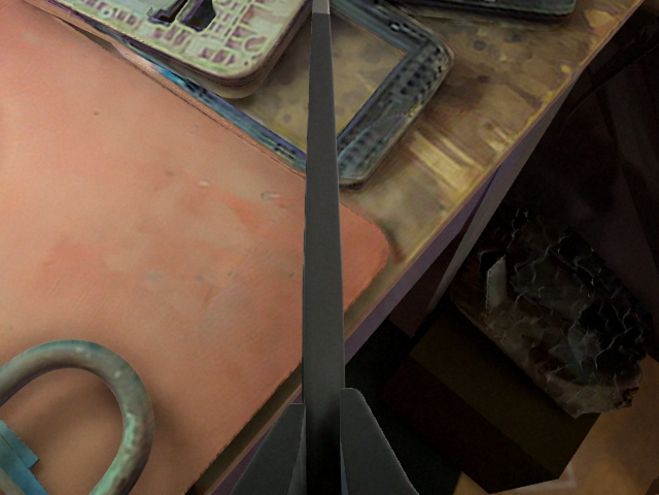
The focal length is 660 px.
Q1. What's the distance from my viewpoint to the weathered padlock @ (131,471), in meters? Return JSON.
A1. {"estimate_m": 0.141}

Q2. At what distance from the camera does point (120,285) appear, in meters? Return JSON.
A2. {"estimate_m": 0.174}

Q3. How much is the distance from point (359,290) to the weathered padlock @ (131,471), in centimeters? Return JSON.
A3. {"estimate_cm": 7.3}

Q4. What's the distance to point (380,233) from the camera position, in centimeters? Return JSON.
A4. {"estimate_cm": 18.7}

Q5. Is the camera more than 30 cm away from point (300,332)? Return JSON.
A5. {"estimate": false}

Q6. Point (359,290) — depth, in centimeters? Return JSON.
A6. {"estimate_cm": 17.9}

